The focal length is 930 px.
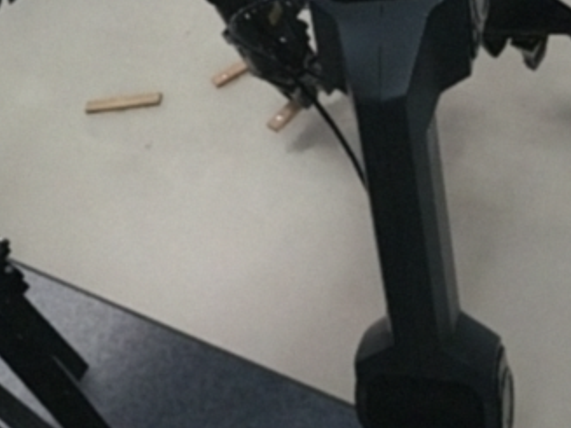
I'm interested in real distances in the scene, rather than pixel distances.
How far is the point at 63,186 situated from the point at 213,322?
1.003 feet

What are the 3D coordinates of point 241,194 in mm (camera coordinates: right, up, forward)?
(-50, 22, 1055)

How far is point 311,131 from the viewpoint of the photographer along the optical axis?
42.55 inches

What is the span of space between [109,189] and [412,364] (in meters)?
0.57

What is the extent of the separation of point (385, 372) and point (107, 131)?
636 millimetres

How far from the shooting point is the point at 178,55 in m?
1.23

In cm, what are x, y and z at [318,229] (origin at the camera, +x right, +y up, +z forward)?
(3.3, -1.6, 99.9)

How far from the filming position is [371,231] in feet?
3.22

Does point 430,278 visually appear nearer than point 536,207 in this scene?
Yes

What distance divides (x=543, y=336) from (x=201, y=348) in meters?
1.07

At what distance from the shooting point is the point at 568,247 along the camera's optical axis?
0.91 metres

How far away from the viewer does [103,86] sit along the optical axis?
123.2 cm

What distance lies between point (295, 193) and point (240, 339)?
0.598ft

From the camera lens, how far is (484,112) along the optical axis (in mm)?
1029

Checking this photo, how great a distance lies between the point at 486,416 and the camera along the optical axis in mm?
638

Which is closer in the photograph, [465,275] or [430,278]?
[430,278]

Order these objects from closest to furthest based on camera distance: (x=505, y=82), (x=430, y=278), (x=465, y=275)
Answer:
(x=430, y=278), (x=465, y=275), (x=505, y=82)

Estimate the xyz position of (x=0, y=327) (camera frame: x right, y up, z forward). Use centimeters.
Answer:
(-22.6, -9.2, 72.4)

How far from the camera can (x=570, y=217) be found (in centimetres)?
93.0

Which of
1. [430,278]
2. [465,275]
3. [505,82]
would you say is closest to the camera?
[430,278]

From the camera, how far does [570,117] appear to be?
995 mm

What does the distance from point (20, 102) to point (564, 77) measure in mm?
701
